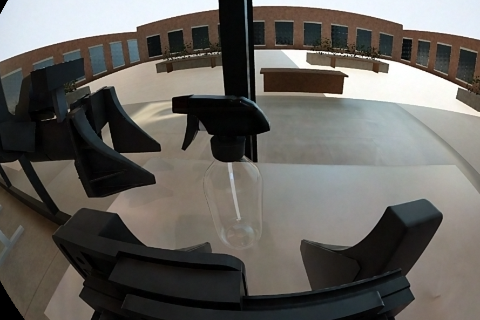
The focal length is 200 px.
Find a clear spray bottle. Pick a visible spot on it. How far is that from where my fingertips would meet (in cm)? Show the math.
Where the fingertips would meet: pixel (255, 246), depth ≈ 14.6 cm
Clear spray bottle: pixel (232, 181), depth ≈ 17.6 cm
Forward = object depth − fingertip depth = 17.6 − 14.6 = 3.0 cm
Right of the fingertips ≈ -2.1 cm
Down from the fingertips ≈ -4.9 cm
Straight-line distance = √(forward² + right² + down²) = √(3.0² + (-2.1)² + (-4.9)²) = 6.1 cm
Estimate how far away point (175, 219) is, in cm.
27.6
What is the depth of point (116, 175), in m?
0.18
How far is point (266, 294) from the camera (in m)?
0.18
